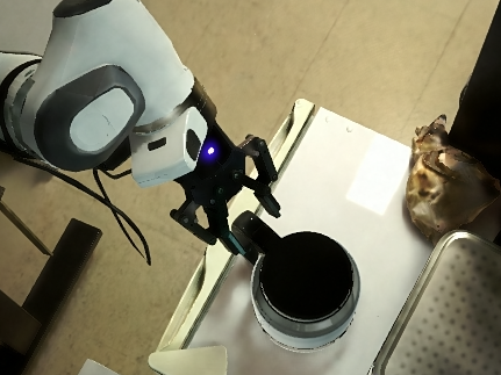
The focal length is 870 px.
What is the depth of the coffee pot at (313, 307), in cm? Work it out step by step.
True size ≈ 14.1 cm
Opposite edges: (251, 289), (354, 260)
Size in pixels = √((354 - 251)² + (289 - 260)²) = 107 px
Depth = focal length · true size / size in pixels = 870 · 14.1 / 107 = 114.6 cm
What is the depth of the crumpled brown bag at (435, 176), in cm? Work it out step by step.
True size ≈ 14.6 cm
Opposite edges: (411, 147), (471, 220)
Size in pixels = √((471 - 411)² + (220 - 147)²) = 94 px
Depth = focal length · true size / size in pixels = 870 · 14.6 / 94 = 135.1 cm
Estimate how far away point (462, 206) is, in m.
1.265
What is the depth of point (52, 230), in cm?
215.8
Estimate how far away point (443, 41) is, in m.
2.396
